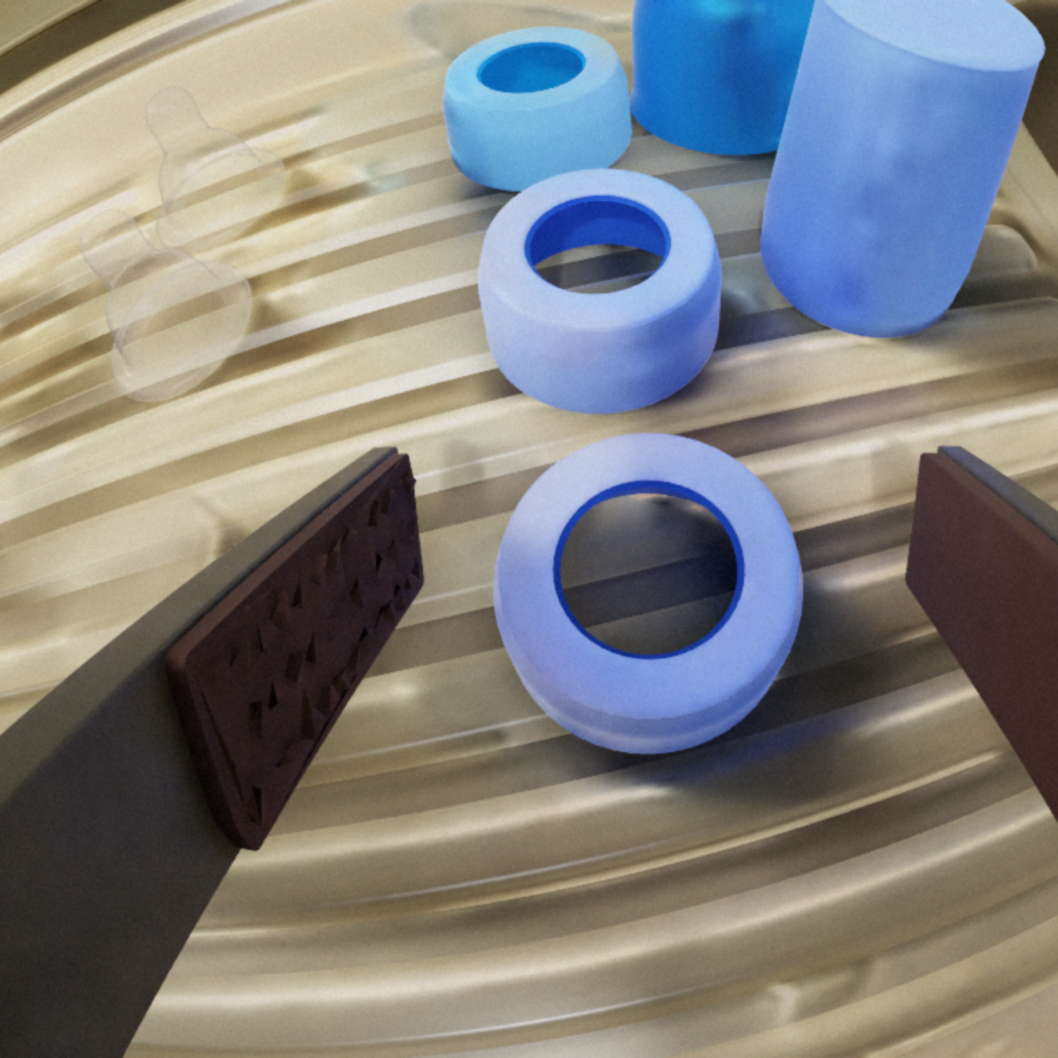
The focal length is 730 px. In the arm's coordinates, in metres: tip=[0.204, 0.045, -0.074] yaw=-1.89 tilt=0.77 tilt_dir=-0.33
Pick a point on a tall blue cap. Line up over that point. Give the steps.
Tall blue cap: at (937, 72)
Going straight down, the gripper lands at: (665, 576)
Error right in the image ≈ 0.037 m
Error up in the image ≈ 0.050 m
Image right, in the arm's axes = (cos(yaw), sin(yaw)) = (cos(-1.89), sin(-1.89)) = (-0.314, -0.949)
Image up, in the arm's axes = (-sin(yaw), cos(yaw)) = (0.949, -0.314)
Move = error right · image right + error up · image up = 0.037 · (-0.314, -0.949) + 0.050 · (0.949, -0.314) = (0.036, -0.051) m
Goal = tip + move = (0.204, 0.045) + (0.036, -0.051) = (0.240, -0.006) m
Distance to move = √(0.036² + (-0.051)²) = 0.062 m
Lined up to begin with (within 0.02 m)? 0.062 ≥ 0.02, so no
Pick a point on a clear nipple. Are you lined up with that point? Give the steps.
Clear nipple: at (197, 207)
Going straight down, the gripper lands at: (665, 576)
Error right in the image ≈ -0.111 m
Error up in the image ≈ 0.088 m
Image right, in the arm's axes = (cos(yaw), sin(yaw)) = (cos(-1.89), sin(-1.89)) = (-0.314, -0.949)
Image up, in the arm's axes = (-sin(yaw), cos(yaw)) = (0.949, -0.314)
Move = error right · image right + error up · image up = -0.111 · (-0.314, -0.949) + 0.088 · (0.949, -0.314) = (0.118, 0.078) m
Goal = tip + move = (0.204, 0.045) + (0.118, 0.078) = (0.322, 0.123) m
Distance to move = √(0.118² + 0.078²) = 0.141 m
Lined up (within 0.02 m)? 0.141 ≥ 0.02, so no
